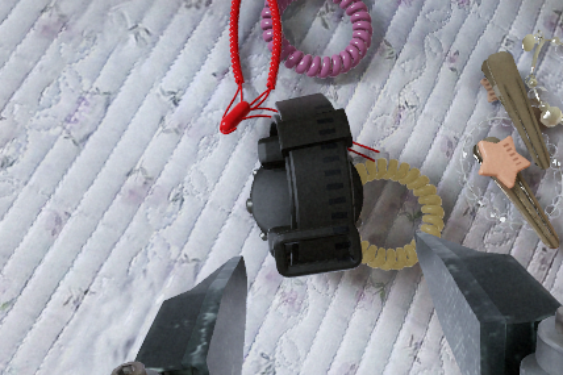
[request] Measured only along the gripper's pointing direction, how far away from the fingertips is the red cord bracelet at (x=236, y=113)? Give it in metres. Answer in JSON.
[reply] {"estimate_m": 0.088}
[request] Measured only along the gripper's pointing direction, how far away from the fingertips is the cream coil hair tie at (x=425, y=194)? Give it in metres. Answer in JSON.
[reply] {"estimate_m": 0.088}
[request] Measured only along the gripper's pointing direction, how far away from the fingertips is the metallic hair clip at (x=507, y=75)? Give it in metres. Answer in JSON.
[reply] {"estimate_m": 0.119}
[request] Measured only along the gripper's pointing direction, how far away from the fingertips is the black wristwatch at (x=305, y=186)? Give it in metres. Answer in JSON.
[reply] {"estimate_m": 0.031}
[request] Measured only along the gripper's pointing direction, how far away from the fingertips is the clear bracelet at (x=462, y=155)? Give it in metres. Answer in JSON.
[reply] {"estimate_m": 0.103}
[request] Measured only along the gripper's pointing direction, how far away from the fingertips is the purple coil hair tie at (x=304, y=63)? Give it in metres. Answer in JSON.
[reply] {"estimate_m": 0.112}
